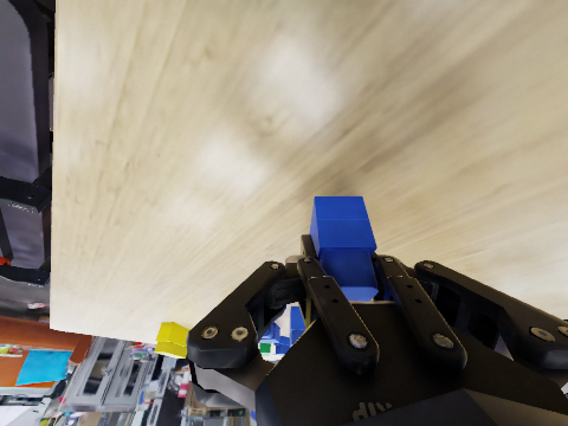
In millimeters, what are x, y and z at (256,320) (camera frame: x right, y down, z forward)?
(-13, 47, 98)

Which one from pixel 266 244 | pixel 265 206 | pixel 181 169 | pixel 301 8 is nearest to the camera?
pixel 301 8

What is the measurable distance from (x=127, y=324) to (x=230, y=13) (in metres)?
0.675

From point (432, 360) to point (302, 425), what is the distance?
4.1cm

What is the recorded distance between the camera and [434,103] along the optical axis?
0.126 m

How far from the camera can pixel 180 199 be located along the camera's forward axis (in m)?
0.192

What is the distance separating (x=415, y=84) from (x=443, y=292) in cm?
11.0

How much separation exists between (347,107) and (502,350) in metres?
0.128

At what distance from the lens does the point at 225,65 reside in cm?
11.4

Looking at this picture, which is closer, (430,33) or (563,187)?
(430,33)

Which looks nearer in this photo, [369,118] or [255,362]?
[255,362]

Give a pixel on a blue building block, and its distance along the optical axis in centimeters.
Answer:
[322, 206], 13.8 centimeters

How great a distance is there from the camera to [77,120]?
139 mm

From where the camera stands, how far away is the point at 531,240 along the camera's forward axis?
226 mm

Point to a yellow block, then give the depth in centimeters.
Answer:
(172, 343), 49.6 centimeters

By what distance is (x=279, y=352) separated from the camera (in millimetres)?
566

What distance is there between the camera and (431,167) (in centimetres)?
15.9

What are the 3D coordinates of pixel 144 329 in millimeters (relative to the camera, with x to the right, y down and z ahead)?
(-362, 301, 574)

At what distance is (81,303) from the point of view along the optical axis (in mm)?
422
